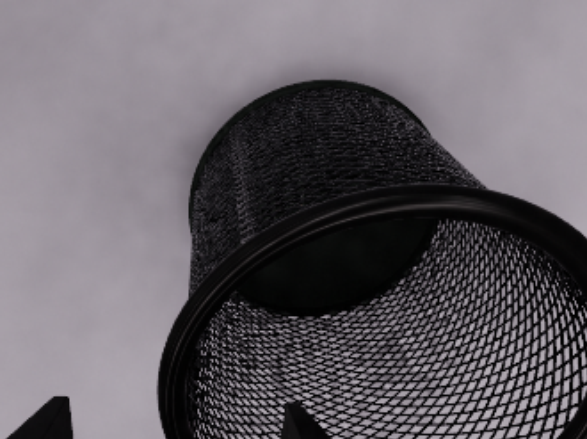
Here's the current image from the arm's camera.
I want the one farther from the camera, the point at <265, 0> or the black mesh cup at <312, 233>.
the point at <265, 0>

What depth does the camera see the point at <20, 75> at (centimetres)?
17.4 cm

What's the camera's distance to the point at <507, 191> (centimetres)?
21.4 cm

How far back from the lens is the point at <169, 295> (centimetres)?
21.3 cm

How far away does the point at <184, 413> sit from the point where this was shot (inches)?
4.4 in

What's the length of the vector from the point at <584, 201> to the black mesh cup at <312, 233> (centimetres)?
15.3 cm

